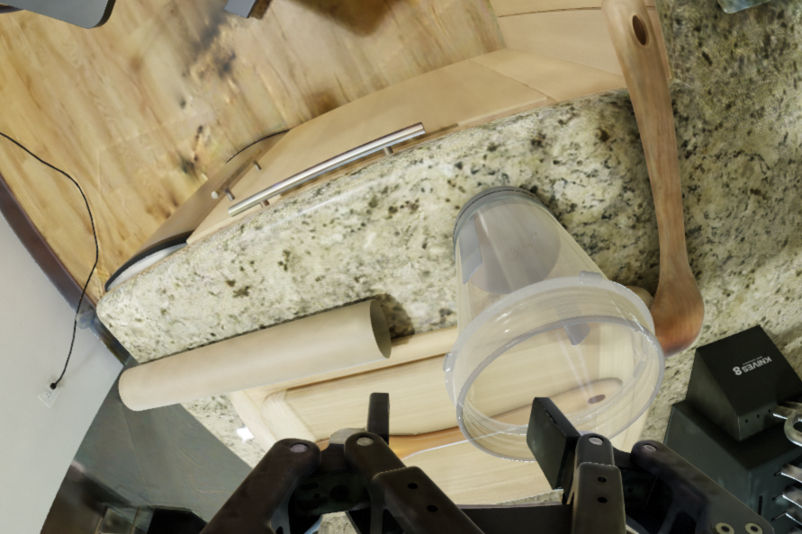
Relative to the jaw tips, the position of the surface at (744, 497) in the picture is lower.
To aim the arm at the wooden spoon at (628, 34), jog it 11.4 cm right and 20.3 cm up.
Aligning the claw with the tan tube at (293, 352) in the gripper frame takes 10.4 cm left and 2.0 cm down.
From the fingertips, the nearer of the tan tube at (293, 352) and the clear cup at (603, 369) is the clear cup.
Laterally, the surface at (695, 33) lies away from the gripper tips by 17.8 cm right.
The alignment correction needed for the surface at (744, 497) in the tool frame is 28.4 cm right and 12.8 cm down.
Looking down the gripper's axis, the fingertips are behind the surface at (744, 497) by 4.9 cm.
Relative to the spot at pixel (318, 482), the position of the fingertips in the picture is higher.
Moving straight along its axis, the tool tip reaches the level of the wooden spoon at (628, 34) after 5.6 cm.
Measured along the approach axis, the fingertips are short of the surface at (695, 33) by 6.2 cm.
